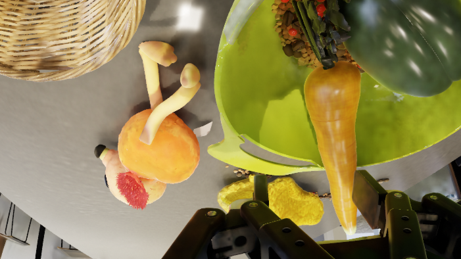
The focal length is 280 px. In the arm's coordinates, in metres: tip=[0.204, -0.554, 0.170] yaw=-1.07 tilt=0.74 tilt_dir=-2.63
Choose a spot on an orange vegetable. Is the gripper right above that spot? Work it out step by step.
Orange vegetable: pixel (324, 94)
Where the gripper would land: (292, 69)
Offset right in the picture ≈ 0.009 m
Offset up in the picture ≈ 0.034 m (measured parallel to the ground, though from here the point appears below the landing spot)
Picture right, in the arm's axes = (cos(yaw), sin(yaw)) = (cos(-1.07), sin(-1.07)) = (0.480, -0.877)
Picture up, in the arm's axes = (-sin(yaw), cos(yaw)) = (0.877, 0.480)
Move = offset right · picture right + offset up · picture up = 0.009 · (0.480, -0.877) + 0.034 · (0.877, 0.480) = (0.034, 0.008) m
Target = tip + move = (0.204, -0.554) + (0.034, 0.008) = (0.238, -0.546) m
Distance to move = √(0.034² + 0.008²) = 0.035 m
Lined up (within 0.02 m)? 0.035 ≥ 0.02, so no
